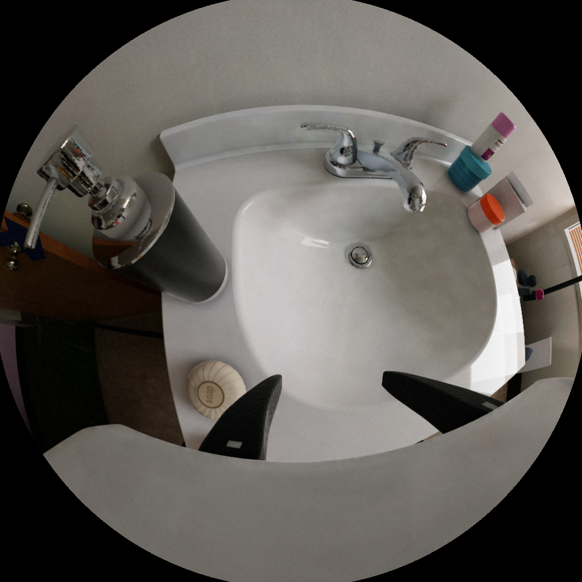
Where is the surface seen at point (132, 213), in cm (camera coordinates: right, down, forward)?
(-8.0, -3.9, 7.6)

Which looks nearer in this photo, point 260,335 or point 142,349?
point 260,335

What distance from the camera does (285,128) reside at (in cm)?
22.6

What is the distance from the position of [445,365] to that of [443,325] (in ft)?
0.268

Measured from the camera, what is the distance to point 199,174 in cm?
24.6

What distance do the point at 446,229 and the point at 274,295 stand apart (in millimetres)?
346

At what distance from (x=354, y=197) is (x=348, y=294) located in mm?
163

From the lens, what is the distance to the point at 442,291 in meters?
0.305

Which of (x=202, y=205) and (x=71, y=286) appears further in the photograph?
(x=71, y=286)

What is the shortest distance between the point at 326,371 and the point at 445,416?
173 millimetres

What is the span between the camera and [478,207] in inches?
8.74

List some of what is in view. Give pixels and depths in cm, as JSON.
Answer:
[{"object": "teal blue container", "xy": [457, 173], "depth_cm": 24.4}, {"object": "soap dispenser", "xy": [170, 264], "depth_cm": 10.8}, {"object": "jar", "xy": [481, 223], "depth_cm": 22.8}, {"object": "faucet handle", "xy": [343, 149], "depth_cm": 21.1}]

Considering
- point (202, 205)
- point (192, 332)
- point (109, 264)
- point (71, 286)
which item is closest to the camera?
point (109, 264)

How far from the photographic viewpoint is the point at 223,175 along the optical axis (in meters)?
0.246

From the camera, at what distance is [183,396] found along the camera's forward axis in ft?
0.609

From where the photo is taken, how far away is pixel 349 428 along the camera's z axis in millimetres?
184

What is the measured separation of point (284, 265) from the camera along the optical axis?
30.2cm

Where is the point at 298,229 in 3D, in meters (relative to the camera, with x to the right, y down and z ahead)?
(0.012, -0.100, 0.326)
